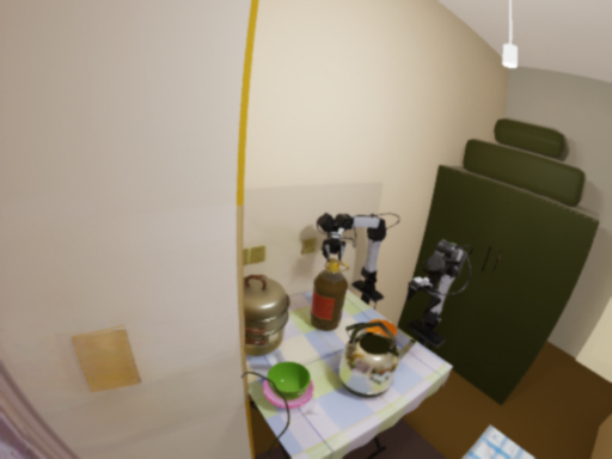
Distance between the steel kettle at [372, 368] and the large oil bottle at [319, 314] please
Estimated: 430 millimetres.

Distance between the green bowl at [291, 381] and the steel steamer tier at [262, 325] please
Estimated: 241 millimetres.

Distance between pixel [317, 325] and pixel [396, 361] please
Estimated: 467 millimetres.

Distance between pixel [371, 350] and pixel [349, 357] please
Estimated: 220 millimetres.

Distance between pixel [375, 385] and pixel [301, 384] please
Estimated: 269 millimetres.

what is distance of the green bowl at [291, 381] to the camera
Roughly 966 millimetres.

How far away from the viewer does the large oil bottle at [319, 314] sit?
It's about 1283 millimetres away.

